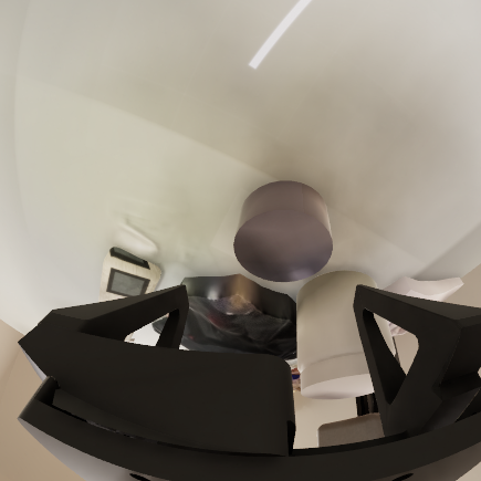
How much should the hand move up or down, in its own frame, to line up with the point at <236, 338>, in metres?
down 0.080
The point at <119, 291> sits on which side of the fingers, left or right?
left
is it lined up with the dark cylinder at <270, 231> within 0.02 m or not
No.
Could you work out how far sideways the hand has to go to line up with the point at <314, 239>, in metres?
right 0.023
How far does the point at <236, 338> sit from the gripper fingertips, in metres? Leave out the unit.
0.103
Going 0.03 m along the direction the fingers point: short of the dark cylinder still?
No.
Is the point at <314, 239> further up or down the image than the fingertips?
Up.
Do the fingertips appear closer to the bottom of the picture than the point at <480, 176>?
Yes.
